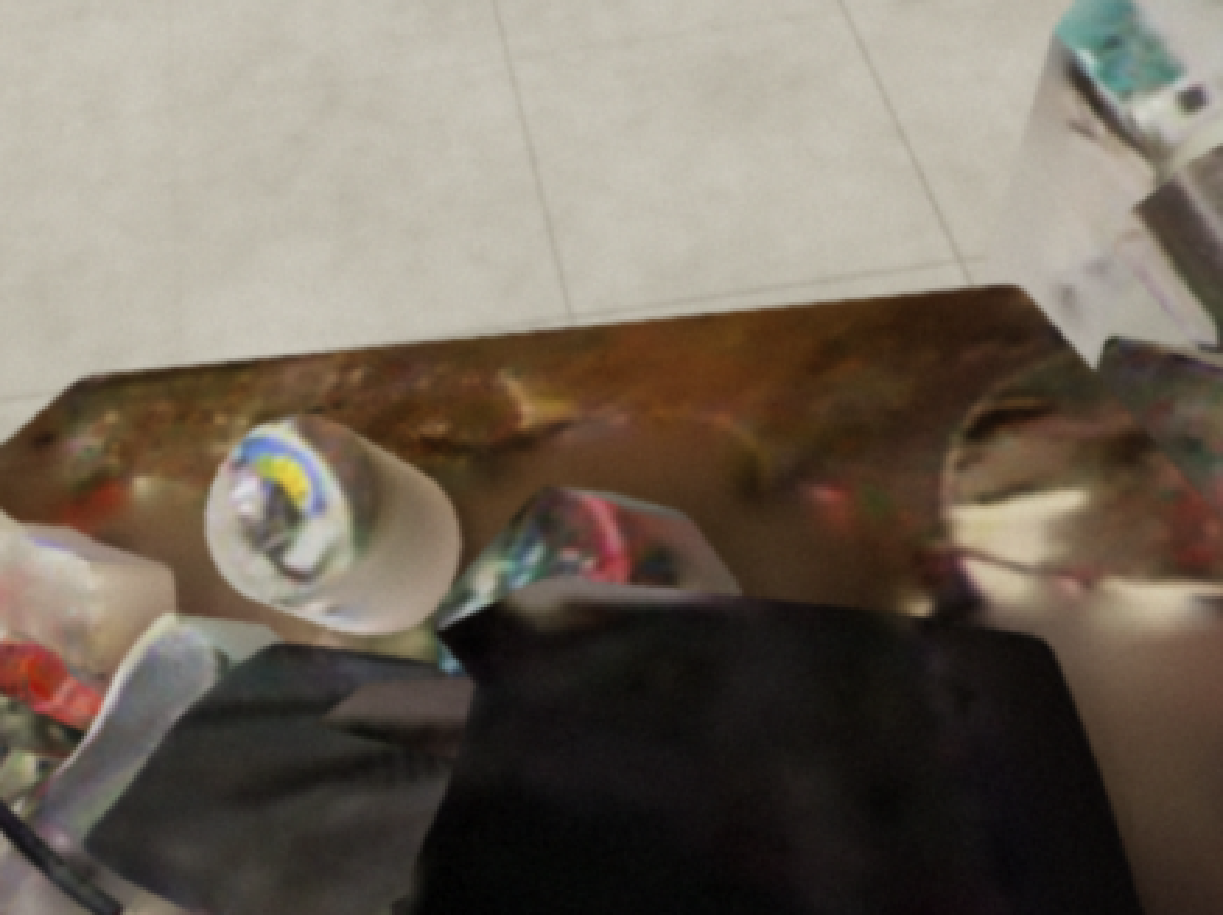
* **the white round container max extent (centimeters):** 9.0
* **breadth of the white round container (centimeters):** 6.0
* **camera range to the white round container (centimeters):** 51.1
